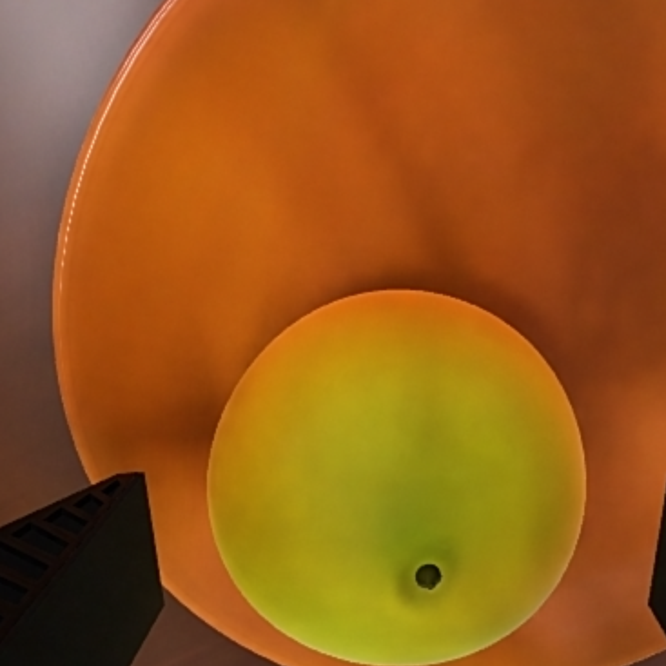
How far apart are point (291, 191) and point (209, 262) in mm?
22

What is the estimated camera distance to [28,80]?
13.0 cm

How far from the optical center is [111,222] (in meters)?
0.123

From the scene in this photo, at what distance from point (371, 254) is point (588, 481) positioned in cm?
9.0

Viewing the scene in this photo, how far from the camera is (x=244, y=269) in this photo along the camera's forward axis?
0.139 meters

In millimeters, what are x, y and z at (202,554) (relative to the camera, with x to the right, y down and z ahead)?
(-31, 54, 155)

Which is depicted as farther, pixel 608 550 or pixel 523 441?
pixel 608 550

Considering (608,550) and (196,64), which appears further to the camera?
(608,550)

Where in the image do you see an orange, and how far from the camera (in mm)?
[414,532], 97 mm

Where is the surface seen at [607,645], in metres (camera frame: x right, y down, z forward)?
(0.081, 0.092, 0.173)

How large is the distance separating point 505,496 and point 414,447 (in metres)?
0.017

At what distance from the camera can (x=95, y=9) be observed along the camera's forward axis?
12.6 cm

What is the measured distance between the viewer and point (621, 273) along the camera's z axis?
0.475ft

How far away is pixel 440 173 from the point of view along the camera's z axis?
0.135m

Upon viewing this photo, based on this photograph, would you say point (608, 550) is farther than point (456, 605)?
Yes

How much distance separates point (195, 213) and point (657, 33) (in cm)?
9.8

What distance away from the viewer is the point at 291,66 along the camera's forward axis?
4.74 inches

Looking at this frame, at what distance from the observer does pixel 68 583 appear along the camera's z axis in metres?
0.085
